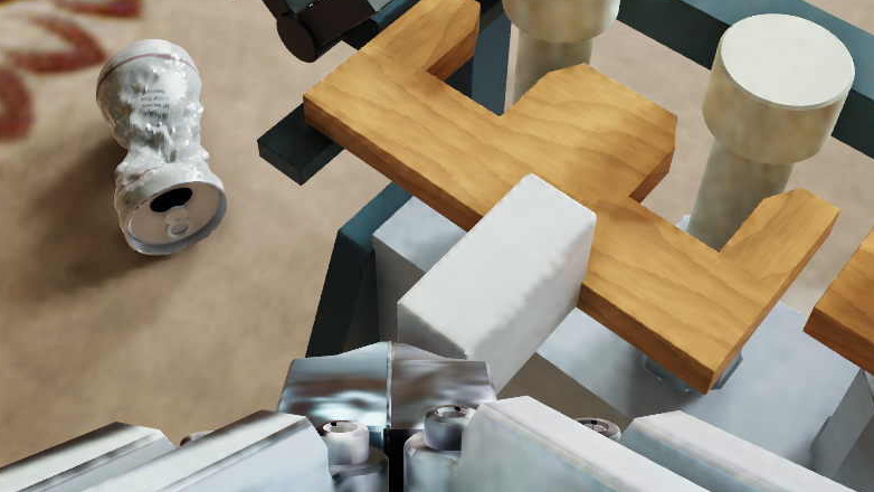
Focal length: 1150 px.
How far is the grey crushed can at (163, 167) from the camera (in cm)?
61.5
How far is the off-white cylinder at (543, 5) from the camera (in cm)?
23.2
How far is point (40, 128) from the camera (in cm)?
65.5
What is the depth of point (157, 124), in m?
0.605
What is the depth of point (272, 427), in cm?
9.8
